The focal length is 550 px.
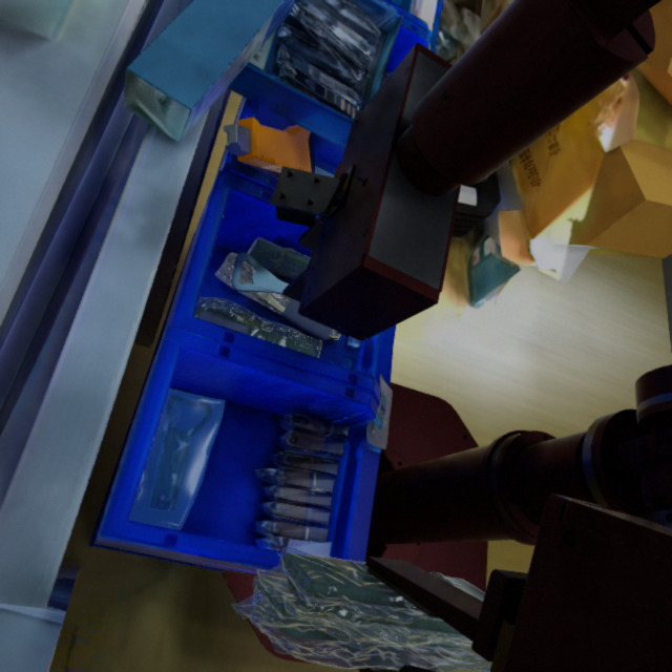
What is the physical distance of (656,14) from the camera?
1.20 metres

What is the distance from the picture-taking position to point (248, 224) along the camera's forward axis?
41.7 cm

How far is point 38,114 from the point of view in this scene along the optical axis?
0.724ft

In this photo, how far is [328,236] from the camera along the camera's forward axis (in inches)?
12.07

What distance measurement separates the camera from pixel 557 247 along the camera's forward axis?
144.1cm

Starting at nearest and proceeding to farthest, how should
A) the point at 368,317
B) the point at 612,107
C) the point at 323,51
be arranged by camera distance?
the point at 368,317
the point at 323,51
the point at 612,107

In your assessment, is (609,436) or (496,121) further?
(609,436)

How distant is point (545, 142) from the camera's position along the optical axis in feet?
4.74

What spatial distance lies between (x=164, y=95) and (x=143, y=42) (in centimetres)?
11.8

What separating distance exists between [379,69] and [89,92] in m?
0.27

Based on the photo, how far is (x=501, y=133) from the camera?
0.22 m

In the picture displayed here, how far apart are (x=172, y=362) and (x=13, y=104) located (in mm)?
155

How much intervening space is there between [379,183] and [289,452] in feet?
0.71

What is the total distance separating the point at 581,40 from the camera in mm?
178

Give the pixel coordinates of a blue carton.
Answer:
[205,69]

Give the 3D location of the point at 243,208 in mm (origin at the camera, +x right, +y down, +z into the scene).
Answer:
(-67, -92, 401)

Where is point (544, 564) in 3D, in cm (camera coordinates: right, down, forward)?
(6.0, 6.6, 16.0)

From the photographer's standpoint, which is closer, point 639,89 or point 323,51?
point 323,51
